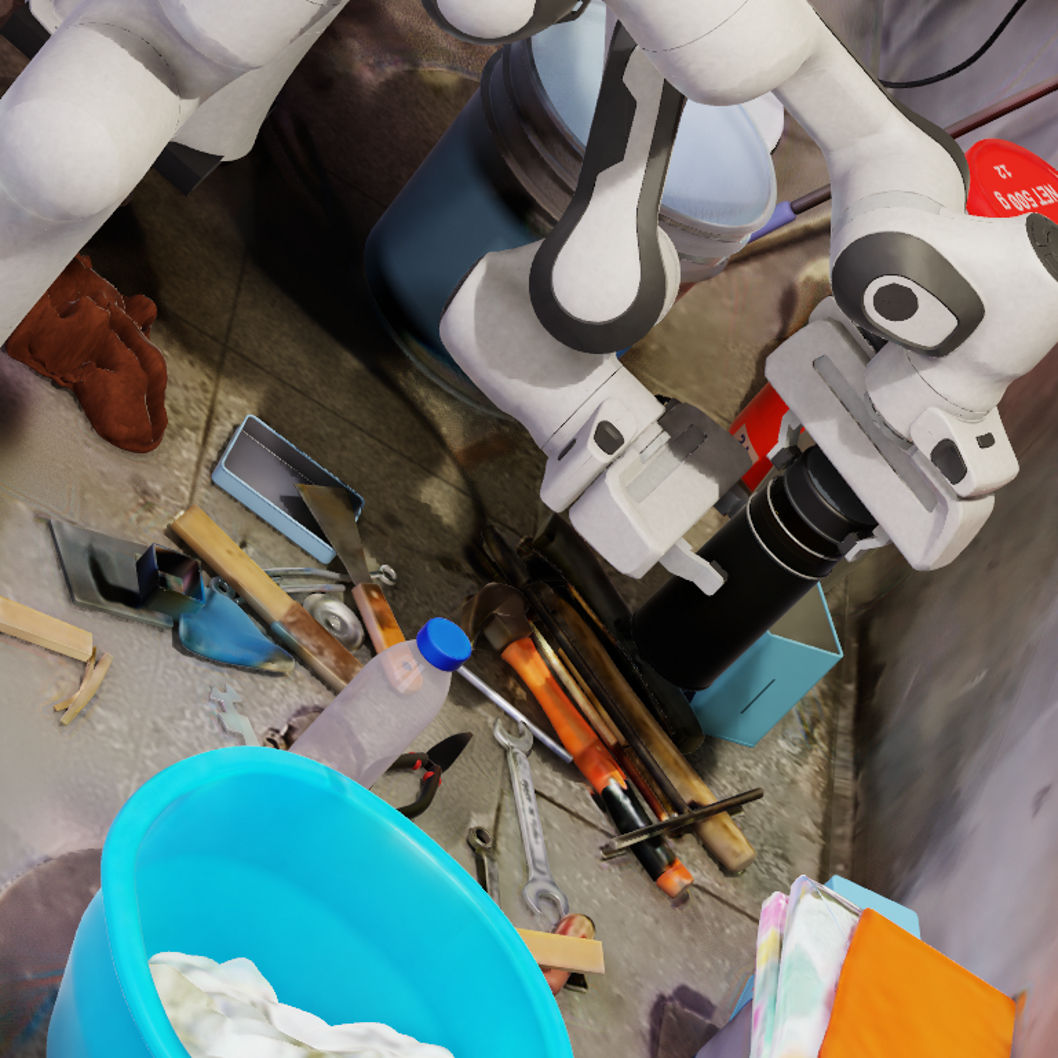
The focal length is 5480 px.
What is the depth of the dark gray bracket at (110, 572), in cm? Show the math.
Actual size ≈ 11.5 cm
Endpoints: (59, 559), (205, 598)
Size in pixels = sqrt((205 - 59)^2 + (598 - 559)^2) = 151 px
Depth = focal length * actual size / size in pixels = 5480 * 11.5 / 151 = 417.4 cm
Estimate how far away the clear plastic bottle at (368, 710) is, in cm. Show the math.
Actual size ≈ 6.3 cm
Endpoints: (344, 688), (407, 746)
Size in pixels = sqrt((407 - 344)^2 + (746 - 688)^2) = 86 px
Depth = focal length * actual size / size in pixels = 5480 * 6.3 / 86 = 401.4 cm
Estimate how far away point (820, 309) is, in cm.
400.4
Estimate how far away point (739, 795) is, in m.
4.352
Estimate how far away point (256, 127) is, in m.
4.531
